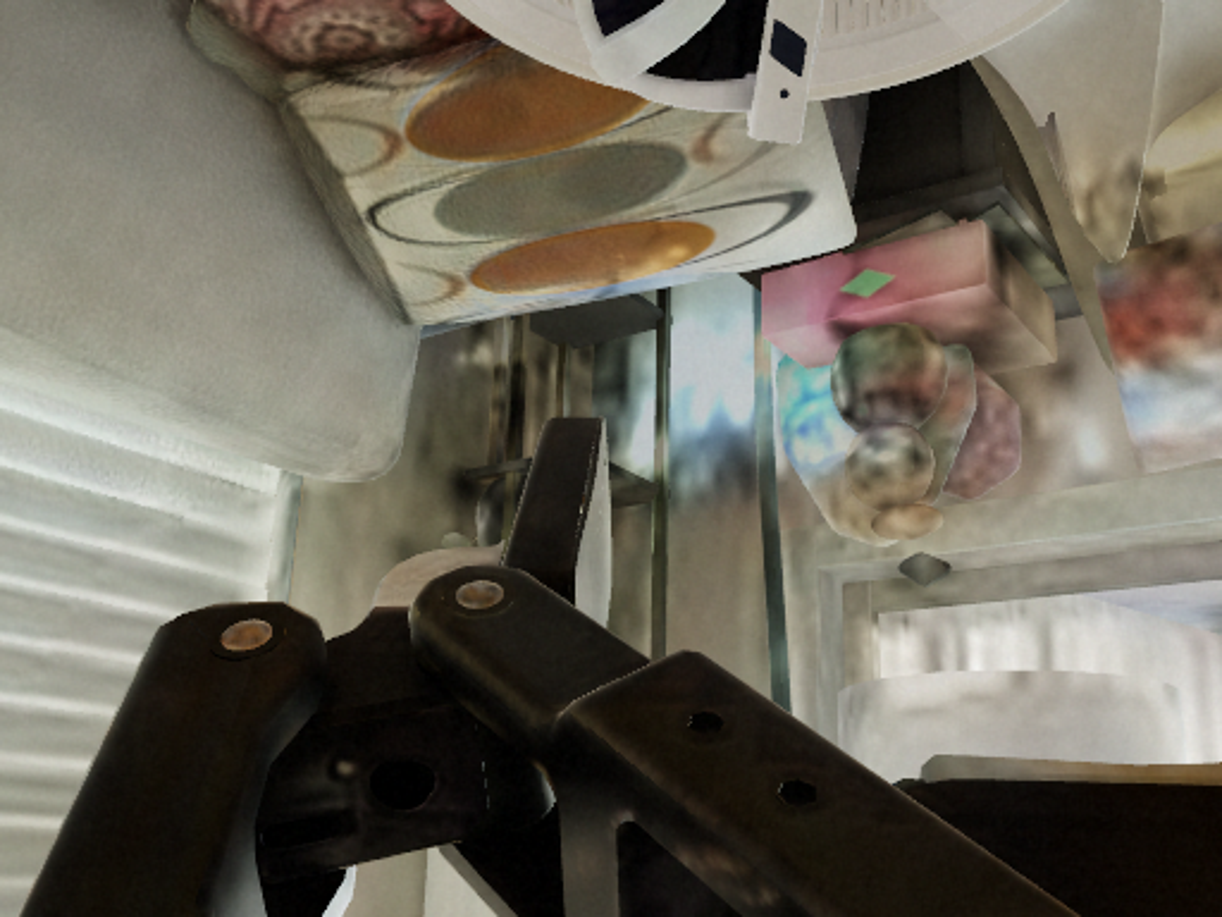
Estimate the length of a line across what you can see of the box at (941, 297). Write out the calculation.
True span ≈ 35.0 cm
Edges: (761, 297), (1049, 297)
Apparent span = 1049 - 761 = 288 px
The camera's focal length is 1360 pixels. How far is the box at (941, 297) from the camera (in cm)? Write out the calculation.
Distance = focal length · true span / apparent span = 1360 · 35.0 / 288 = 165.3 cm
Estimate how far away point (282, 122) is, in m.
1.36
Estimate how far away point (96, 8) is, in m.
1.19
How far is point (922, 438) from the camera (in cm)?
153.0
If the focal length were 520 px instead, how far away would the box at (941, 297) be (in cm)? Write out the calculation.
Distance = focal length · true span / apparent span = 520 · 35.0 / 288 = 63.2 cm
